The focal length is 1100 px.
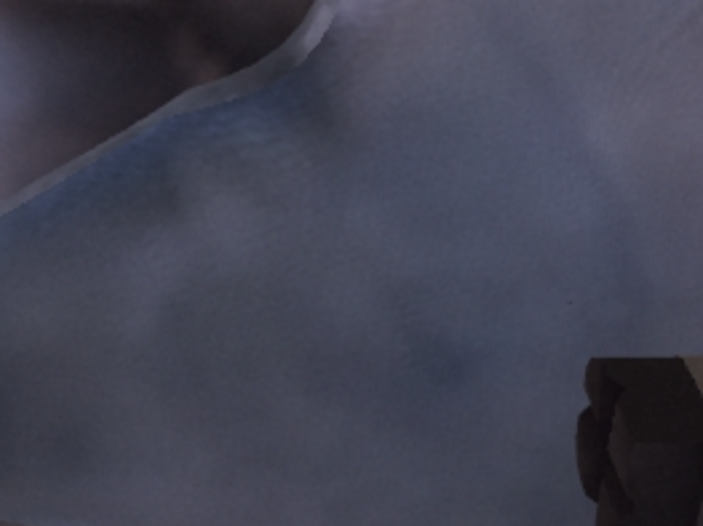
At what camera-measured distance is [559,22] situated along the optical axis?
20.8 cm

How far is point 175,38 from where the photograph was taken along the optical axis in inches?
14.12

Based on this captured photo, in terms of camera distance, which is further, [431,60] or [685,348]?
[685,348]

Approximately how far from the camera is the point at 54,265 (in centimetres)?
20.0

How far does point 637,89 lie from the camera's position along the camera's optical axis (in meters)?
0.22

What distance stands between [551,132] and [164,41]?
185mm

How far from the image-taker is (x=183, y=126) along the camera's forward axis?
8.39 inches

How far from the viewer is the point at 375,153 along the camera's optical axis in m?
0.21

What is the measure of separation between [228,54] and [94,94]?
3.9cm

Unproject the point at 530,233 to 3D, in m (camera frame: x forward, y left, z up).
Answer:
(0.218, -0.035, 0.006)

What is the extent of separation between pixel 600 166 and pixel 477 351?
4.5cm

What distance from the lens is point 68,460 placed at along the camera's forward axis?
21.2 centimetres

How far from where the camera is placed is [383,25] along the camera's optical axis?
0.20m

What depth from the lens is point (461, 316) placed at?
22.3 centimetres

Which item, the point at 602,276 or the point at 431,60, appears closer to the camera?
the point at 431,60

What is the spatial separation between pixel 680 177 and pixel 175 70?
0.538 ft

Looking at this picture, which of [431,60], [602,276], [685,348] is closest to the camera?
[431,60]

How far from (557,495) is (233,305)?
0.295 ft

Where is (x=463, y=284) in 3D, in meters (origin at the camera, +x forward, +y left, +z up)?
(0.220, -0.022, -0.004)

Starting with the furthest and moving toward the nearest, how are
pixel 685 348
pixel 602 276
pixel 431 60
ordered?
1. pixel 685 348
2. pixel 602 276
3. pixel 431 60

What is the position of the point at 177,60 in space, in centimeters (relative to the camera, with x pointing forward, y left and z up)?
(34.0, 5.5, 6.4)
